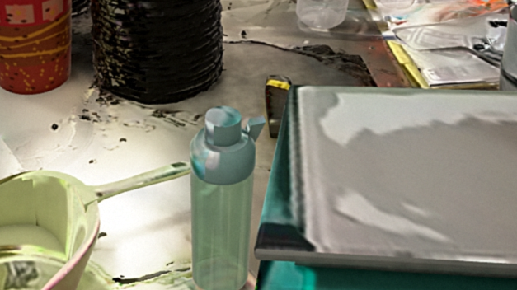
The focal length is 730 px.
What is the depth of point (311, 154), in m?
0.702
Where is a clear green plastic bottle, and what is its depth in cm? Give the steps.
Position in the image: (224, 219)
Opposite edges: (191, 231), (250, 231)
Apparent span = 250 - 191 = 59 px
Real span: about 6.6 cm
Depth = focal length * real span / apparent span = 730 * 6.6 / 59 = 81.7 cm
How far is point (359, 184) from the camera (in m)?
0.666
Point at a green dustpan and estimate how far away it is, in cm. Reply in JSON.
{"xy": [29, 235], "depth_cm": 93.9}
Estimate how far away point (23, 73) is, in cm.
115.1
